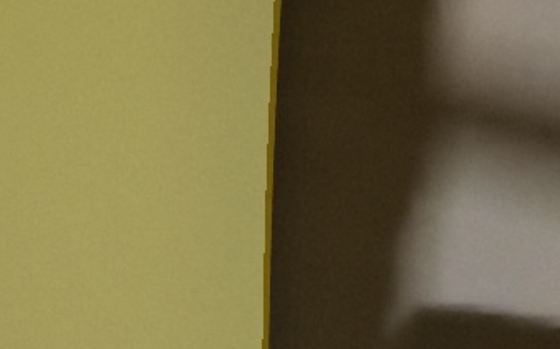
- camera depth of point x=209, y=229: 10.3 cm
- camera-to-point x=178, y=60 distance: 9.7 cm
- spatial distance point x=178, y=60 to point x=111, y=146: 0.8 cm
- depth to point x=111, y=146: 10.0 cm
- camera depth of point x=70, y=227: 10.3 cm
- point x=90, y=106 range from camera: 9.9 cm
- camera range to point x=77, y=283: 10.5 cm
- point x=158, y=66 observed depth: 9.8 cm
